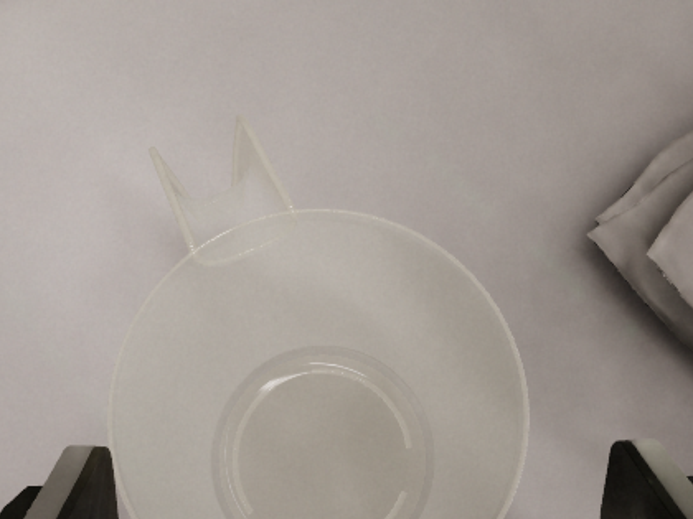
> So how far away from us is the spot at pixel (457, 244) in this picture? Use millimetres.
about 249 millimeters
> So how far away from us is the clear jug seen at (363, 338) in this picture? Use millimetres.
about 214 millimeters
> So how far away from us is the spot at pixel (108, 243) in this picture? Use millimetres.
about 247 millimeters
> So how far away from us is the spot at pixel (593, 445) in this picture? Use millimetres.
about 223 millimeters
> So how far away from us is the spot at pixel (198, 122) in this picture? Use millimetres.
about 267 millimeters
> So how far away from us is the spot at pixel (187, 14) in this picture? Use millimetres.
about 288 millimeters
